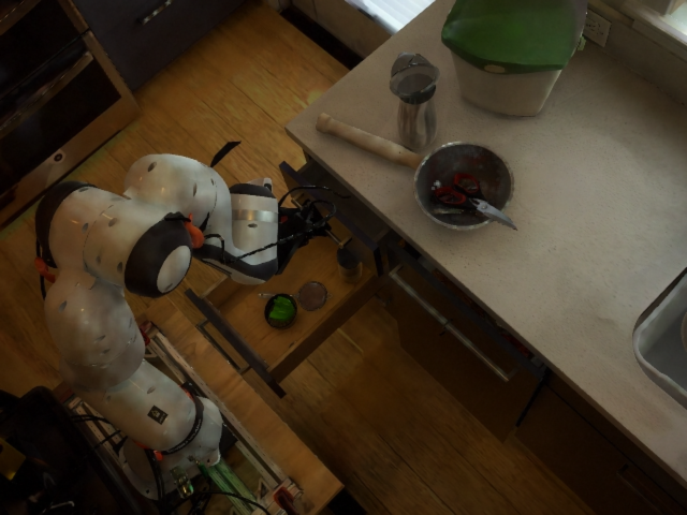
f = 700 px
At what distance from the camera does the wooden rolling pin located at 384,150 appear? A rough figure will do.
I'd say 149 centimeters.
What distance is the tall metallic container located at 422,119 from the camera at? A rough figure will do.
It's 143 centimeters away.
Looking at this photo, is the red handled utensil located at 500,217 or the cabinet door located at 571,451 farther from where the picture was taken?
It would be the cabinet door.
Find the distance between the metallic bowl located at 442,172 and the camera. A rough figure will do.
Depth: 147 centimeters.
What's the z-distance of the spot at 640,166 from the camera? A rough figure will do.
Maybe 144 centimeters.
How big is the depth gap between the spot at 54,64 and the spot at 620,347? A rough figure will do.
Just about 100 centimeters.
